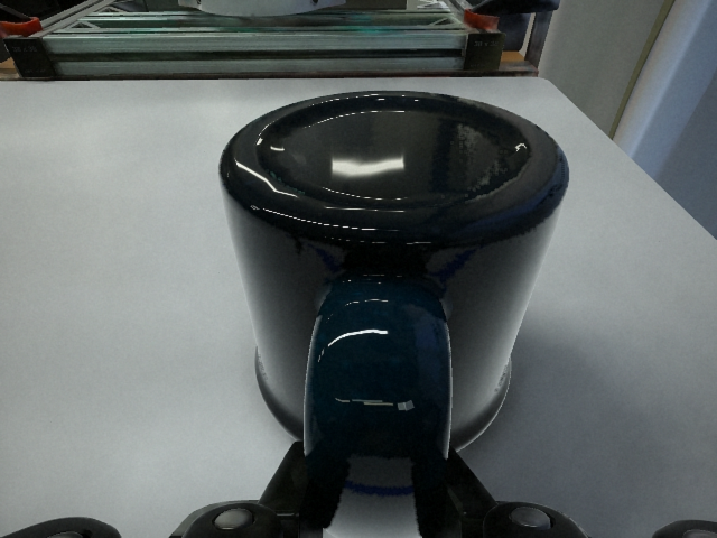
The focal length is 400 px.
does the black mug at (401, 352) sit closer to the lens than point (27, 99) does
Yes
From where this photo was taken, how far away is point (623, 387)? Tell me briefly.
Estimated at 162 millimeters.
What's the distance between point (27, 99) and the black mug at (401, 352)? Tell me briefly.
492 millimeters
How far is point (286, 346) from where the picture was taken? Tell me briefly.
Looks like 112 millimeters.
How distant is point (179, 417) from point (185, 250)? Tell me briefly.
approx 102 millimeters
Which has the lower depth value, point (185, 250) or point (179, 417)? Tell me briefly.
Point (179, 417).
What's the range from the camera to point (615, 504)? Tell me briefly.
Approximately 131 millimeters.
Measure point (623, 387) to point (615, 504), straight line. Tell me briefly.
About 48 millimeters, straight-line.
